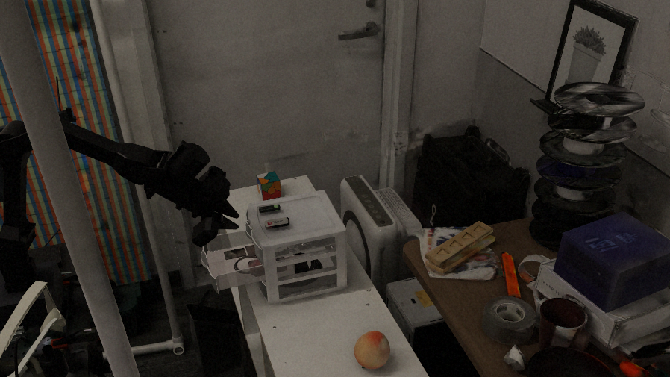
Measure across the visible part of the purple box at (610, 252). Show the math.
True size ≈ 18.7 cm
Endpoints: (598, 220), (629, 303)
Size in pixels = √((629 − 598)² + (303 − 220)²) = 89 px
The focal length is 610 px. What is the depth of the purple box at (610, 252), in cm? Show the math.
Depth = focal length × true size ÷ size in pixels = 610 × 18.7 ÷ 89 = 128.2 cm
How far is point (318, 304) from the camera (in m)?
1.426
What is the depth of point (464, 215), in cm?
224.1
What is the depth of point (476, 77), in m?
2.439
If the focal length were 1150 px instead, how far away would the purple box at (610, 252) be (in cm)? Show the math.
Depth = focal length × true size ÷ size in pixels = 1150 × 18.7 ÷ 89 = 241.6 cm
